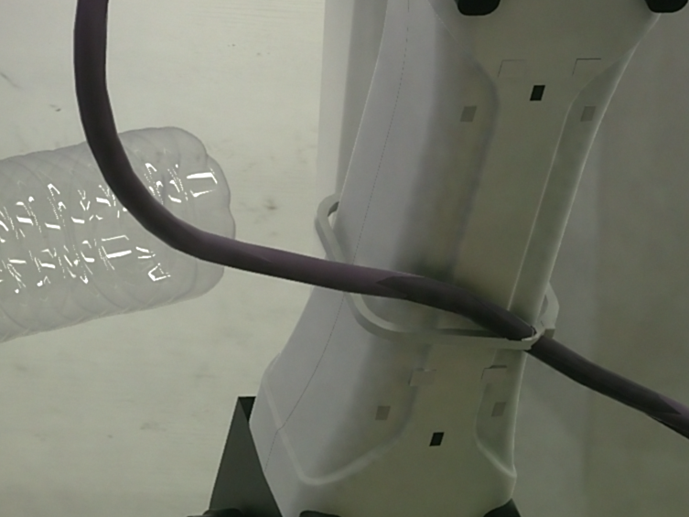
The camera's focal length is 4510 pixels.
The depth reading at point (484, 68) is 3.7 feet.
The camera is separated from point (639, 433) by 4.5 feet.
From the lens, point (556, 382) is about 4.4 feet away.
